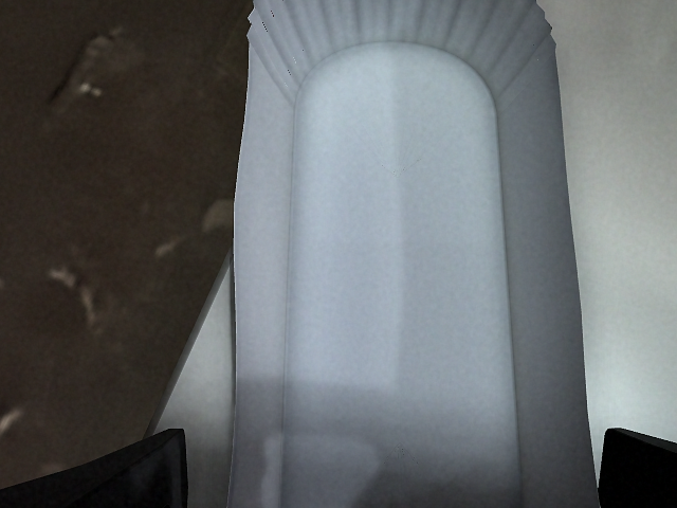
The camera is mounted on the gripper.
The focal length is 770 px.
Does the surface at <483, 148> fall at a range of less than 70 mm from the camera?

nope

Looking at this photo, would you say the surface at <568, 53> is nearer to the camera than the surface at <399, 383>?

nope

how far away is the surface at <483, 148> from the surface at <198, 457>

95 mm

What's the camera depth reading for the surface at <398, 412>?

161 mm

